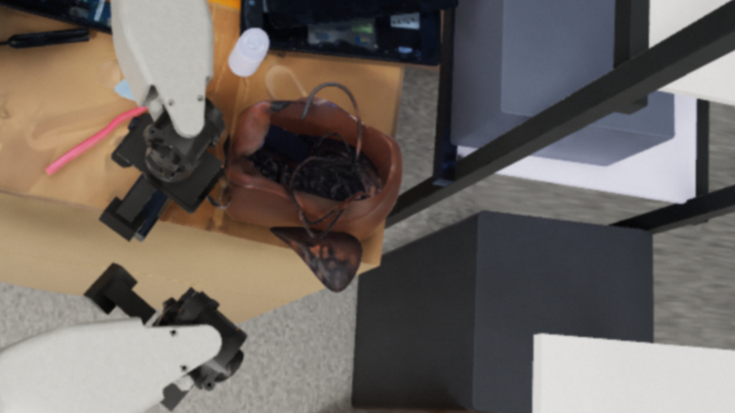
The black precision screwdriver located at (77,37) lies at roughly 1.28 metres from the camera.
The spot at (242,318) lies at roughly 2.23 metres from the camera.
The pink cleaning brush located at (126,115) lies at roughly 1.28 metres from the camera.
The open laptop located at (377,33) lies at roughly 1.42 metres from the camera.
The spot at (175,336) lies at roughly 0.80 metres from the camera.
